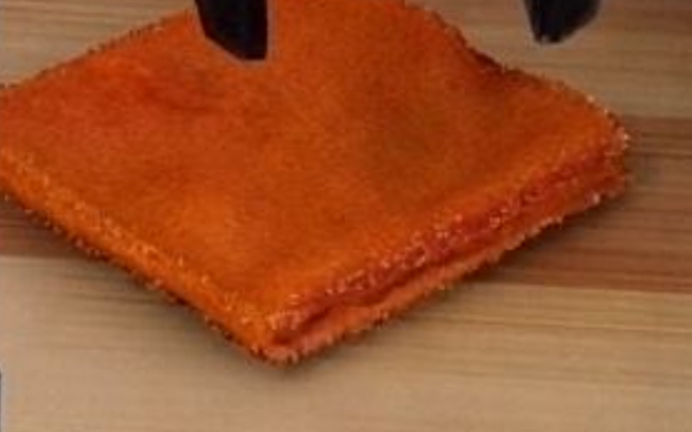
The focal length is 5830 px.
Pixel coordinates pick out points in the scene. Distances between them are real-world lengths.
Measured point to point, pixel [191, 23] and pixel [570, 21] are 5 inches apart.
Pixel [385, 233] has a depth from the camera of 45 inches.
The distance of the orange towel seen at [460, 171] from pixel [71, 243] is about 3 inches.
